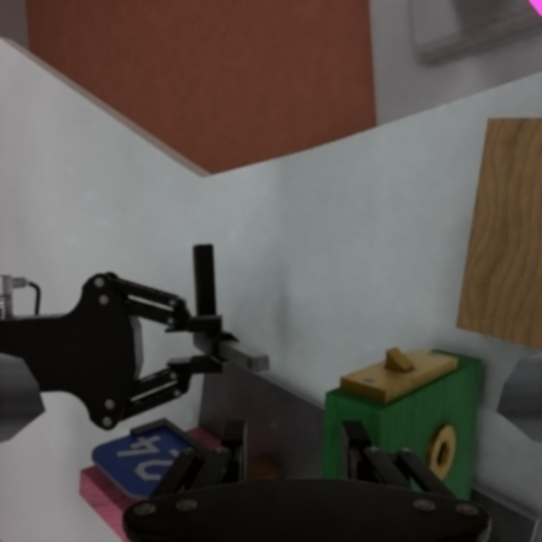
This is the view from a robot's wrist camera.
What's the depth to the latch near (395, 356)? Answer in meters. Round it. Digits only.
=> 0.26
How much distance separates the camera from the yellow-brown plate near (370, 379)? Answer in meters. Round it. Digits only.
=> 0.24
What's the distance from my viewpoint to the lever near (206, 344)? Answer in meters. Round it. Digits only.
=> 0.30
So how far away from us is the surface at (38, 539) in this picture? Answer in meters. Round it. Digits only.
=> 0.81
